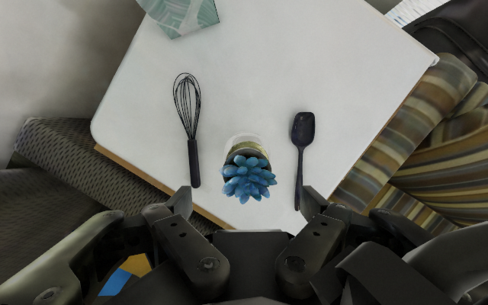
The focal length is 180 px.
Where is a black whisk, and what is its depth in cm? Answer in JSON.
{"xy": [194, 171], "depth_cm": 42.2}
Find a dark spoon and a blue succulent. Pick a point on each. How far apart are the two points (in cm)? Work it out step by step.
Dark spoon: at (301, 129), depth ≈ 42.4 cm
Blue succulent: at (244, 175), depth ≈ 20.4 cm
Offset across the image ≈ 16.0 cm
Depth offset = 42.4 − 20.4 = 22.0 cm
Distance = √(offset across the image² + depth offset²) = √(16.0² + 22.0²) = 27.2 cm
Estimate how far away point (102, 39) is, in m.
0.566
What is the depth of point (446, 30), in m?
0.575
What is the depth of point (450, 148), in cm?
45.6
